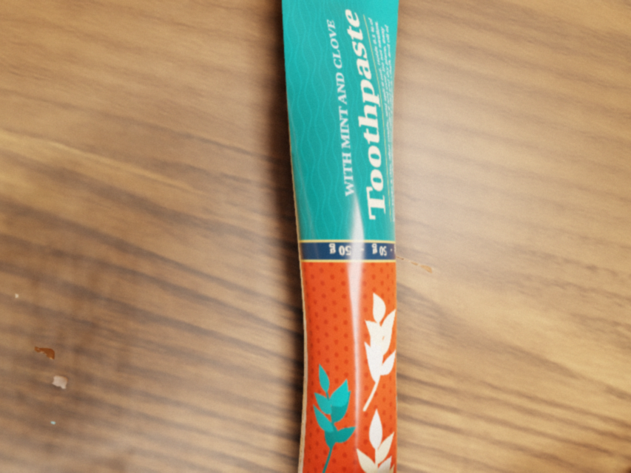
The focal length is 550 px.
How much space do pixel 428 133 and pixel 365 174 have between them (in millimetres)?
33

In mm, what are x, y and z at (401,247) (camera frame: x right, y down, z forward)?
(21, 3, 133)

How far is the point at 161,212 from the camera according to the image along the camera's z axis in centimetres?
12.0

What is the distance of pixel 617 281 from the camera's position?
0.147 m

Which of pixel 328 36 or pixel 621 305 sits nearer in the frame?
pixel 328 36

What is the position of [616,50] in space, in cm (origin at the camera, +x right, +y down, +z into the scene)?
(8.3, -5.1, 14.9)

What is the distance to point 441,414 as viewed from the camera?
0.134 m

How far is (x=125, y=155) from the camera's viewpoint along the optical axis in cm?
11.9

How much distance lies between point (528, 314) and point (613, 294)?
0.087ft

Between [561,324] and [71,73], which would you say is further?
[561,324]

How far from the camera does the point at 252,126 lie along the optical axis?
0.125 meters

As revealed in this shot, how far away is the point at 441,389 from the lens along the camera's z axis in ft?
0.439

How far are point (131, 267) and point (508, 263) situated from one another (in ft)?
0.300

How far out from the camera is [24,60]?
4.51 inches

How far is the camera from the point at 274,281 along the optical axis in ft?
0.411

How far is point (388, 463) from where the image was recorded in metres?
0.109

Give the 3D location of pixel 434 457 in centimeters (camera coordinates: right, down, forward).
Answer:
(2.9, 5.4, 13.3)

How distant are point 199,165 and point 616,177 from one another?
0.111 metres

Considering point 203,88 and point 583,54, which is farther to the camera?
point 583,54

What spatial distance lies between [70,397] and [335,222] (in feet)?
0.216

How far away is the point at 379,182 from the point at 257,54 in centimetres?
4.2
